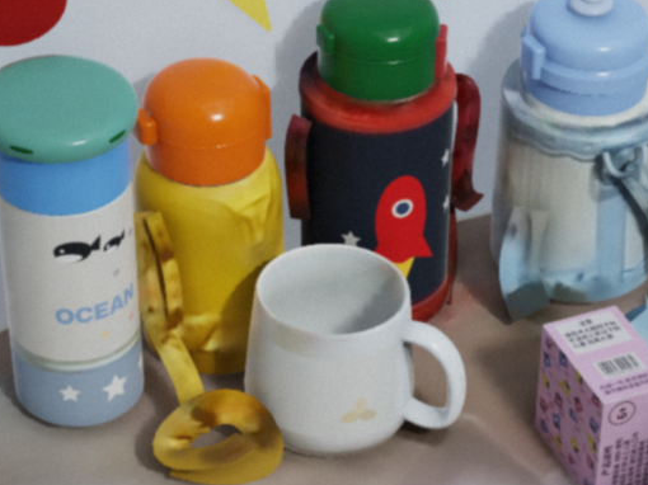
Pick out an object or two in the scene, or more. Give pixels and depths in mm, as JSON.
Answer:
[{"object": "light blue flask", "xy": [581, 172], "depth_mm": 1225}, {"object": "white blue flask", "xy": [69, 288], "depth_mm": 1138}, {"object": "pink toy box", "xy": [587, 425], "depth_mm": 1135}, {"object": "white mug", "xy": [329, 324], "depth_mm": 1227}, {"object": "orange yellow flask", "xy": [200, 226], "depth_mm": 1171}]

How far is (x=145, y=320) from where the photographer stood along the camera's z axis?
1.190m

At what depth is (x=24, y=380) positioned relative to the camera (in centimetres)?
119.0

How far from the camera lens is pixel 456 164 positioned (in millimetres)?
1259

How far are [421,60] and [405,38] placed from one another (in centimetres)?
1.8

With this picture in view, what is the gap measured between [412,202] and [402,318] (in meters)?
0.089

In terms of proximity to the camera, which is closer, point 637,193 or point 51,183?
point 51,183

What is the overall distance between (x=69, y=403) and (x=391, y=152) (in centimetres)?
21.6

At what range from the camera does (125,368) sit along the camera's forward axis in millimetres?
1187

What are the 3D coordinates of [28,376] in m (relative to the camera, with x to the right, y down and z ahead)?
(-0.156, 0.071, 1.185)

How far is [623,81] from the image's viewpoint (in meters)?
1.205

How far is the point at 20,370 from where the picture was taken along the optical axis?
1.189m

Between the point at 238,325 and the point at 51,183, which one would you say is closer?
the point at 51,183

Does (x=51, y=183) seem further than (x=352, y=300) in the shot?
No

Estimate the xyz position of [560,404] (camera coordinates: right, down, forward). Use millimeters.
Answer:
(123, 84, 1161)

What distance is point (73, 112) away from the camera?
1098mm

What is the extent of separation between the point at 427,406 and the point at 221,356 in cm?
12.0

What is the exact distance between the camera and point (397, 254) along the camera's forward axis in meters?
1.228
